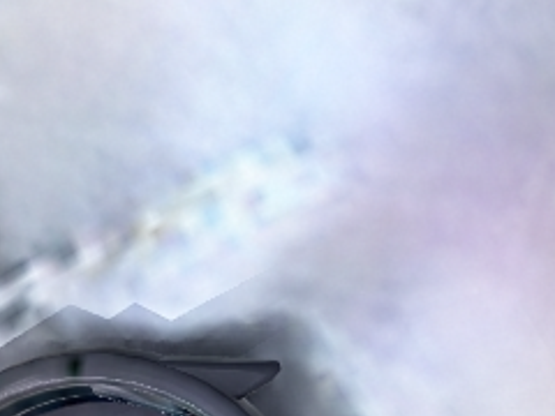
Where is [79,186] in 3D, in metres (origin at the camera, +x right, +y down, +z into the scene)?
(-0.021, -0.002, 0.142)

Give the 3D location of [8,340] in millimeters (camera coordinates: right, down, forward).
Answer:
(-28, 14, 138)

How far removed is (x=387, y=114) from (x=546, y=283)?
0.023 metres

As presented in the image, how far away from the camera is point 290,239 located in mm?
131

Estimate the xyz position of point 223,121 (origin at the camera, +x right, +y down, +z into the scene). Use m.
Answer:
(-0.006, -0.009, 0.140)

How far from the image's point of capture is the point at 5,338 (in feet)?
0.454

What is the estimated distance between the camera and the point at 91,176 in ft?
0.464

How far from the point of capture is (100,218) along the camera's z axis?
0.141 meters

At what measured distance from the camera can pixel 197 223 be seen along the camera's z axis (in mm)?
135

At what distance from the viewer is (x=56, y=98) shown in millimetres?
142

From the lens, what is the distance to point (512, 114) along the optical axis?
0.424ft

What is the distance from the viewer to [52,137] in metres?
0.142

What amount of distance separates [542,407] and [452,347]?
0.011 m

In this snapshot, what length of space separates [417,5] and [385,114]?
1.1 centimetres

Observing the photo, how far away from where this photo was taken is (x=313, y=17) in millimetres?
133
